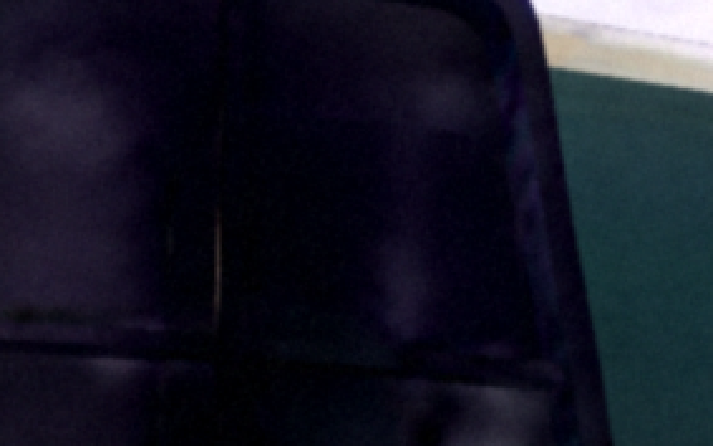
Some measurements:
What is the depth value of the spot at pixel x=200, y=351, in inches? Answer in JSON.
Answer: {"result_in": 4.8}
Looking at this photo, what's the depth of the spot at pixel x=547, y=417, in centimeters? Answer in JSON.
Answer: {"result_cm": 12.6}
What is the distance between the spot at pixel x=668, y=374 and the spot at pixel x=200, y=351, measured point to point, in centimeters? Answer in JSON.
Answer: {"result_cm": 24.5}
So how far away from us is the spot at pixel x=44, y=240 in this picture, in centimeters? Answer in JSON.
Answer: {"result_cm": 12.9}
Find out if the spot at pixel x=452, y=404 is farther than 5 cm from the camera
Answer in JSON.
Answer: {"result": true}
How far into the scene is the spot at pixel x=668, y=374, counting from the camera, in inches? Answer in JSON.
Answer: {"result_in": 13.8}
